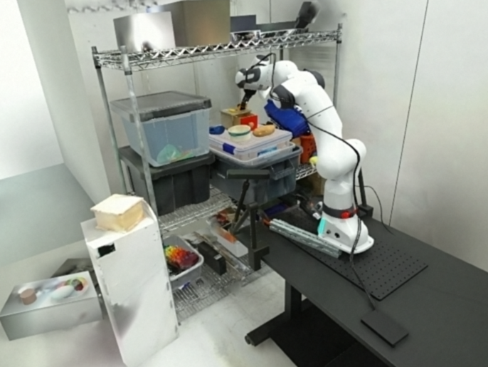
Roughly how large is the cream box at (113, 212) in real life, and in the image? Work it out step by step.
Physical size: about 26.0 cm
Edge pixels: (90, 210), (146, 217)
Apparent size = sqrt((146 - 90)^2 + (217 - 210)^2) = 56 px
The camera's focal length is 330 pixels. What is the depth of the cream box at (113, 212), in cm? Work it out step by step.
Distance = focal length * physical size / apparent size = 330 * 26.0 / 56 = 153.2 cm
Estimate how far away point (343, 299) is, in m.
1.13
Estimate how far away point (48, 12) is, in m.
2.57
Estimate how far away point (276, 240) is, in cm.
146.1
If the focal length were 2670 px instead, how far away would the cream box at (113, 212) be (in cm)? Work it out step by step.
Distance = focal length * physical size / apparent size = 2670 * 26.0 / 56 = 1239.6 cm
